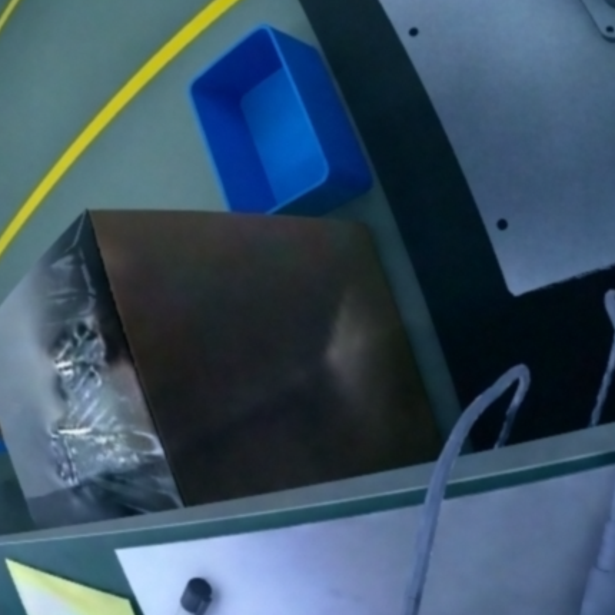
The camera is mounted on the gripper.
Which is nearer in depth, the clear plastic wrap seen at <55, 445> or the surface at <561, 436>?
The surface at <561, 436>
how far away is the clear plastic wrap seen at <55, 445> from the surface at <438, 385>
Give it in centimetres.
63.8cm
Where along the depth axis is the surface at <461, 150>, counting from the camera? Give it in centimetres.
44.7cm
Distance of the surface at <602, 318> from the lens? Give it in centimetres.
75.3cm
Work out how far the surface at <109, 29> is from the camera's viewpoint. Give it in centimetres.
136.4cm
In terms of distance from the camera, does the surface at <527, 356> exceed the surface at <170, 524>?
Yes
